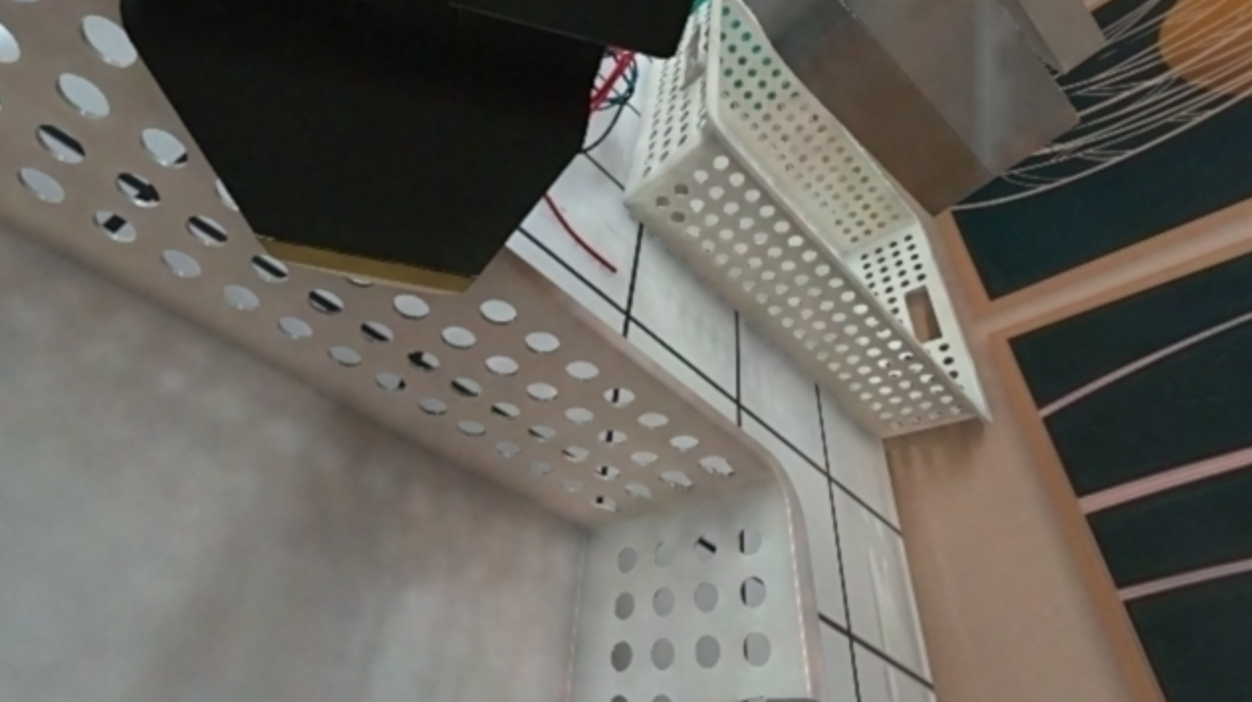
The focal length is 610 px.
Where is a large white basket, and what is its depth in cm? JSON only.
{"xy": [800, 306], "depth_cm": 41.4}
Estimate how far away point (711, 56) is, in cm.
38.1
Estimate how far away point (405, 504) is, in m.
0.184
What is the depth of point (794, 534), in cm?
18.2
